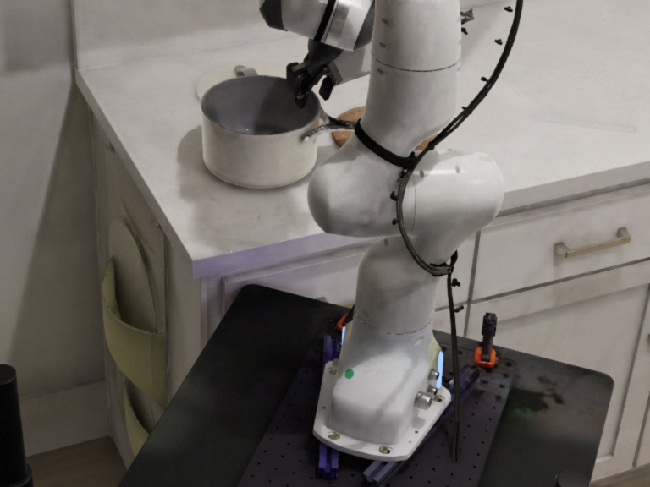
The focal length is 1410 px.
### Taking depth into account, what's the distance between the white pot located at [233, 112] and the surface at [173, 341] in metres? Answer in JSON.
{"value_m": 0.42}

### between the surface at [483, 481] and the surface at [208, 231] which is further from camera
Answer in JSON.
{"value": "surface at [208, 231]"}

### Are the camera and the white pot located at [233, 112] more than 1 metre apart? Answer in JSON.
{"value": true}

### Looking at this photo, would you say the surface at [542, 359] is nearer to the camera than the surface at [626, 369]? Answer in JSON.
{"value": true}

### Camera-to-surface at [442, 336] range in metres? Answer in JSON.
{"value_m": 2.19}

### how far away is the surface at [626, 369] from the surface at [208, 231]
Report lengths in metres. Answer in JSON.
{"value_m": 1.01}

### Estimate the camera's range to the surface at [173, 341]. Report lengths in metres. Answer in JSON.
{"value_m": 2.49}

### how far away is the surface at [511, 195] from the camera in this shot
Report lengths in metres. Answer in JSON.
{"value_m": 2.38}

